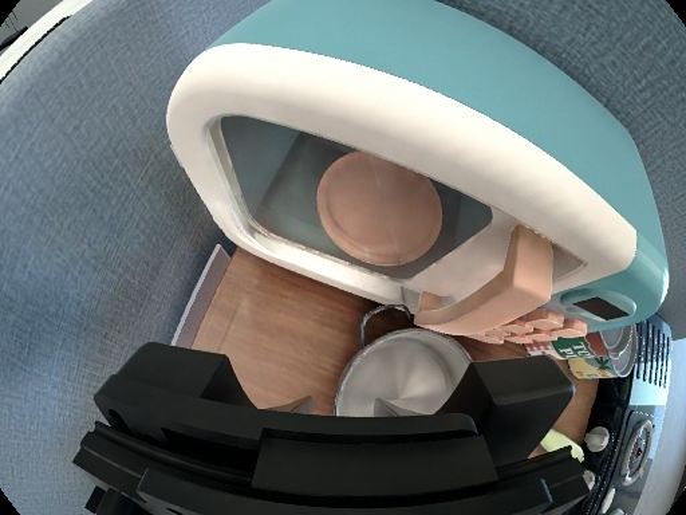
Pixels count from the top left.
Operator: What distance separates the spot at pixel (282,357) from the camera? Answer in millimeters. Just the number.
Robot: 180
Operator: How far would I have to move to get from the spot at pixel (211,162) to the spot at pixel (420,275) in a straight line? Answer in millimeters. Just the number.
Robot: 118
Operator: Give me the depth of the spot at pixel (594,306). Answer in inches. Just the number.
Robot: 3.4
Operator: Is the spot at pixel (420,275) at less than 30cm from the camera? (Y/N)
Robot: Y
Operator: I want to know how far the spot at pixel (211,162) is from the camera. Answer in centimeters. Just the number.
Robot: 9.1
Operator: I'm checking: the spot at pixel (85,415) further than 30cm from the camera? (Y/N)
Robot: N
